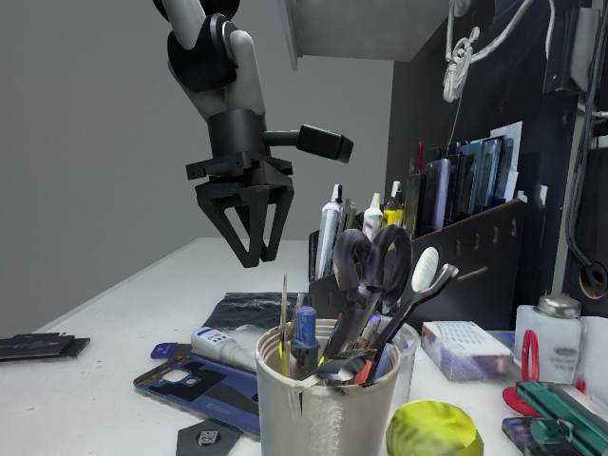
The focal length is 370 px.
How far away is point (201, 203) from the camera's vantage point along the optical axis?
0.346m

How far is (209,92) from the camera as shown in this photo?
1.158 feet

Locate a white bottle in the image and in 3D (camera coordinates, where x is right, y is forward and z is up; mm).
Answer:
(208, 342), at (-110, 436, -133)

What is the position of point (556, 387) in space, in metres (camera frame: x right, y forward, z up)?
(0.194, 0.273, -0.123)

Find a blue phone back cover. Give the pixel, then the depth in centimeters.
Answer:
[223,381], 39.1 centimeters

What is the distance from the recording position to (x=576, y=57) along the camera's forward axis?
386 mm

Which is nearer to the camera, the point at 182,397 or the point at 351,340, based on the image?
the point at 351,340

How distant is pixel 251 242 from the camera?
348mm

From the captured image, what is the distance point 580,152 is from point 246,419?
1.467ft

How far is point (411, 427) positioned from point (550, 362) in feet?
1.368

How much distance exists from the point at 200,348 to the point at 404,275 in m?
0.285

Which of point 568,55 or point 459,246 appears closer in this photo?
point 568,55

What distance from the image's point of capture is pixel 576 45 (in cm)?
38.4

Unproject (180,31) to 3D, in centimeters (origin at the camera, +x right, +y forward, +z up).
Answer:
(-10.2, 31.4, 16.3)

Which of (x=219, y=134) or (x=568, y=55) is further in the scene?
(x=568, y=55)

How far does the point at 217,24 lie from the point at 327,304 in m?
0.340

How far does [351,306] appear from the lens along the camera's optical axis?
0.250m

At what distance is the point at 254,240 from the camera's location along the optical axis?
34.6 cm

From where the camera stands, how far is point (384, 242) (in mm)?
251

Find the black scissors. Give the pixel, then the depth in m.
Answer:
(364, 299), 0.247 m
